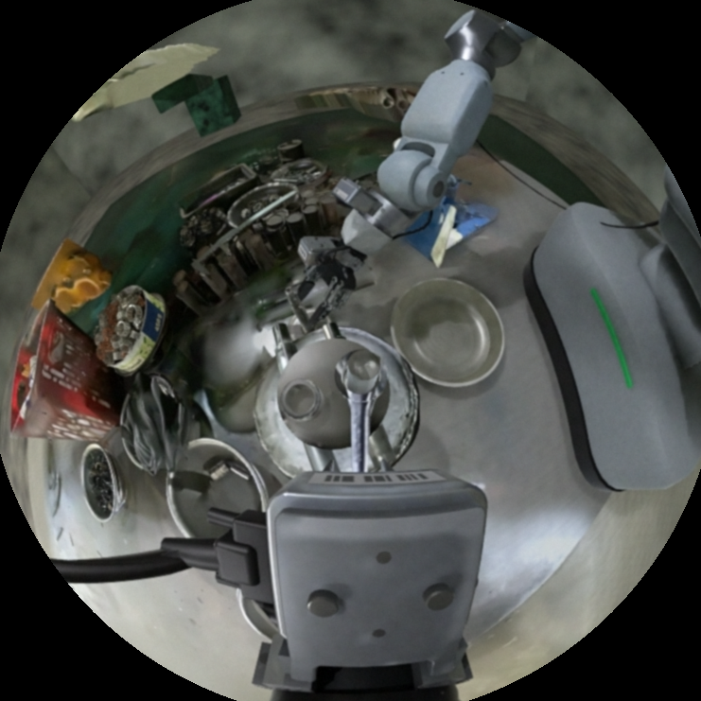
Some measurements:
Input: Distance of the connecting rod at 360,432 from the lens in cm?
Output: 18.8
Input: what is distance between the surface at 144,446 and the connecting rod at 360,432
Measure in cm.
Output: 47.0
Input: Report the depth value at the shallow round dish at 452,319. Measure in cm.
Output: 49.1
Input: Report the point-to-point distance between the red container at 81,399 and the shallow round dish at 452,319. Measure in cm.
Output: 84.8
Input: From the camera's point of view, which is nearer: the red container at 81,399 or the surface at 403,504?
Output: surface at 403,504
